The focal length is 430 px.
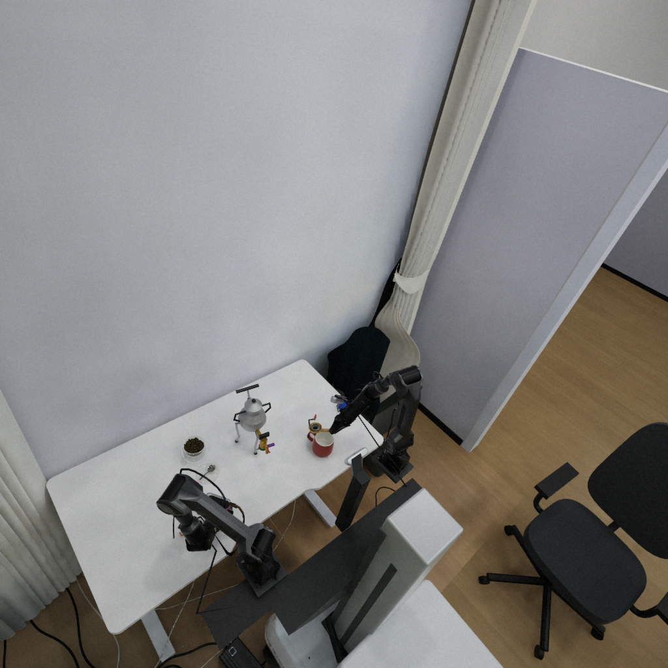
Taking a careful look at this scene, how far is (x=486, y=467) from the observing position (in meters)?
2.863

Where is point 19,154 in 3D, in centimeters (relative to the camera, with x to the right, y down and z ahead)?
(-69.6, -39.7, 95.5)

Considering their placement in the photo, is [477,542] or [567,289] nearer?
[567,289]

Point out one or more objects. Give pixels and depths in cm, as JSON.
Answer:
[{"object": "silver metal pot", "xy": [248, 414], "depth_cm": 165.6}]

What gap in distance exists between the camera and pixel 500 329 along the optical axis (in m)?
2.418

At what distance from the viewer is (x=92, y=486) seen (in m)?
1.579

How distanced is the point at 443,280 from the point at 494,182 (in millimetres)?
637

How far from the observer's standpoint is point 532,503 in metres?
2.716

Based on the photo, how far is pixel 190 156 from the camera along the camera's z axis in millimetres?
1217

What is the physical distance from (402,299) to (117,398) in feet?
4.844

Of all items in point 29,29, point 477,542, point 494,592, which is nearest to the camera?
point 29,29

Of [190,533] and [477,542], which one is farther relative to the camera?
[477,542]

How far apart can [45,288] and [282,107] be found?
2.811ft

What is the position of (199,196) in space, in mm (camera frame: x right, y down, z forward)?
(-409, -419, 1310)

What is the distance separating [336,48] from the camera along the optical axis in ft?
4.334

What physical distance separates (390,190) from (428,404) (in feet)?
5.451

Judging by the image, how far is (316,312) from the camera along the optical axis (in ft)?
6.952

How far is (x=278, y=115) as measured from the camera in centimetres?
132.6
